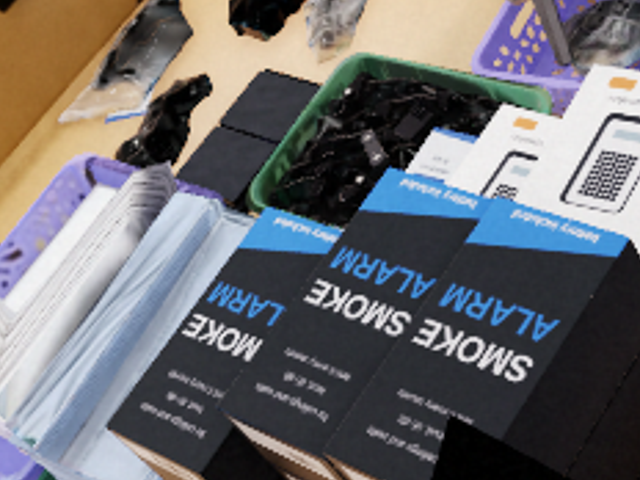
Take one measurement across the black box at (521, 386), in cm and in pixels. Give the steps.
True span ≈ 11.7 cm
Endpoints: (416, 314), (590, 433)
Span in pixels = √((590 - 416)² + (433 - 314)²) = 211 px
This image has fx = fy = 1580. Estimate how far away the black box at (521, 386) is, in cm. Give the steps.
Distance = focal length × true span / span in pixels = 1580 × 11.7 / 211 = 87.6 cm
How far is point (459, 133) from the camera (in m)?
1.294
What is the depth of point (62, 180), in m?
1.464
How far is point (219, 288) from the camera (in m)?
1.029
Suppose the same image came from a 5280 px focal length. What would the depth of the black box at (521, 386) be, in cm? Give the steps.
Distance = focal length × true span / span in pixels = 5280 × 11.7 / 211 = 292.8 cm
